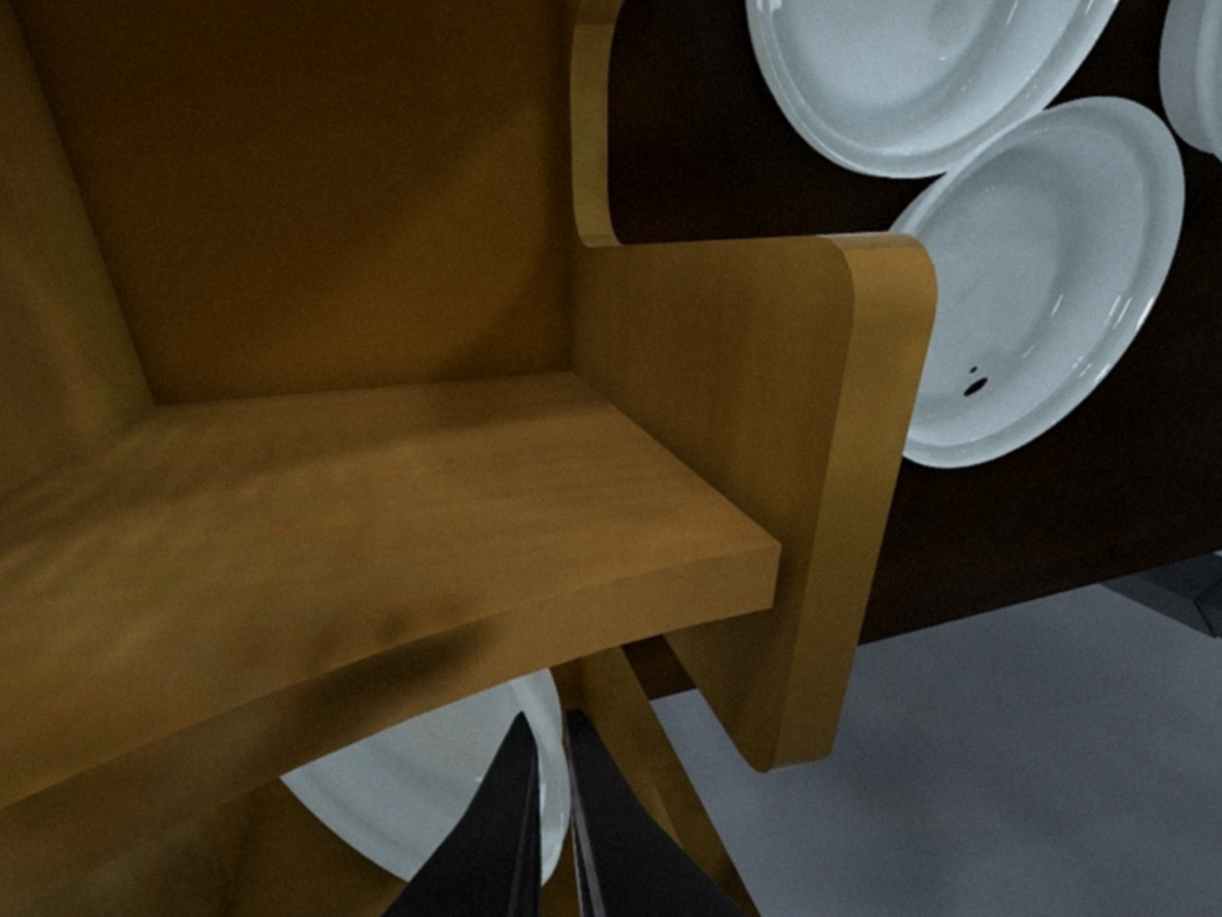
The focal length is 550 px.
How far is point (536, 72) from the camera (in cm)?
11.8
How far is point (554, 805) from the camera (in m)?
0.098
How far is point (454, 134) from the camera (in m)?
0.120
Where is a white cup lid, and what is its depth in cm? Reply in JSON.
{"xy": [1092, 189], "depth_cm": 14.9}
